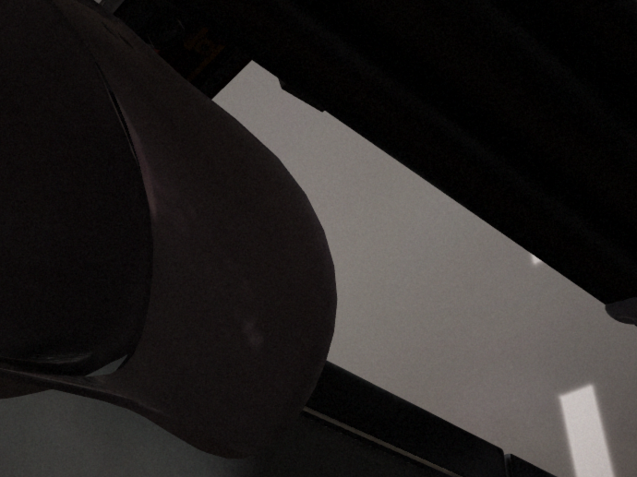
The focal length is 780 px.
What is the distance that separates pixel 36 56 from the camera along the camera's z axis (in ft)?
0.852

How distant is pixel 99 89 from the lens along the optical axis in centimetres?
27.1

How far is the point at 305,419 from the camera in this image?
523mm

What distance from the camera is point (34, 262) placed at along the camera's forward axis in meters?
0.270

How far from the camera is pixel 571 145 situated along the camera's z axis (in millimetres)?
162

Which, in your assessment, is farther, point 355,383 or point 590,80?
point 355,383

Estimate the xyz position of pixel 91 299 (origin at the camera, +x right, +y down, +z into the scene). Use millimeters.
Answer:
(-78, 21, 269)

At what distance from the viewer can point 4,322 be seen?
0.250m

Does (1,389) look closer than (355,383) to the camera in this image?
Yes

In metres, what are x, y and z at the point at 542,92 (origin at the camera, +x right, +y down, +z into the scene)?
(0.044, -0.029, 0.155)

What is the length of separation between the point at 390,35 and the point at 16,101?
174 mm

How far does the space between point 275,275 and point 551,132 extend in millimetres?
155

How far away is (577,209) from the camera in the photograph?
0.169 m

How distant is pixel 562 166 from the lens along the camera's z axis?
16.5 cm

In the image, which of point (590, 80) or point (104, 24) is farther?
point (104, 24)

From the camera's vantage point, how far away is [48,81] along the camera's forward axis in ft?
0.882

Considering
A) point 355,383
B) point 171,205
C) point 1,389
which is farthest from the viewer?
point 355,383

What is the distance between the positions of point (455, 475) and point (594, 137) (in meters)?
0.509

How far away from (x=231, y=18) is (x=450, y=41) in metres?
0.042

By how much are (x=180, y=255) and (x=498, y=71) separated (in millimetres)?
163

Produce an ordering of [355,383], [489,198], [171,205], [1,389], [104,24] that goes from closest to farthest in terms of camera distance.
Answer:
1. [489,198]
2. [1,389]
3. [104,24]
4. [171,205]
5. [355,383]

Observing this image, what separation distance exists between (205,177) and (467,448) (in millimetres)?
447

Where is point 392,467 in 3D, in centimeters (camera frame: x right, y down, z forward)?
(5.4, 16.7, 56.6)
